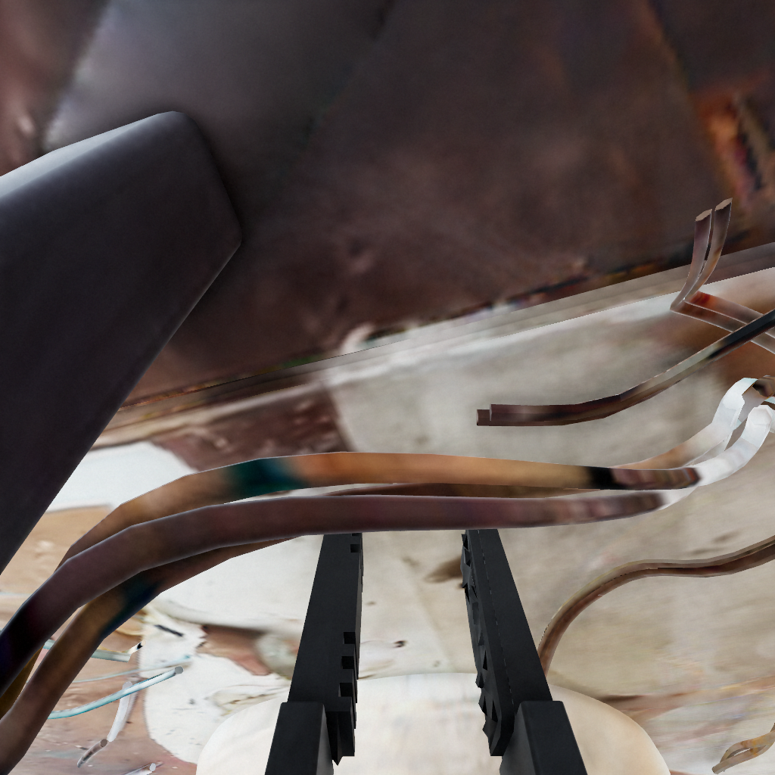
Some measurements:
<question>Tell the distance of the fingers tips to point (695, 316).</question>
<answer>71 mm.</answer>
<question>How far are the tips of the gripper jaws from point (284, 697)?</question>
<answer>110 mm.</answer>
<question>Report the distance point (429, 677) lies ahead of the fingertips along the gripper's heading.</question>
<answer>12 mm.</answer>
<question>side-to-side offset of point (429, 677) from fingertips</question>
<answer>Right by 9 mm.</answer>
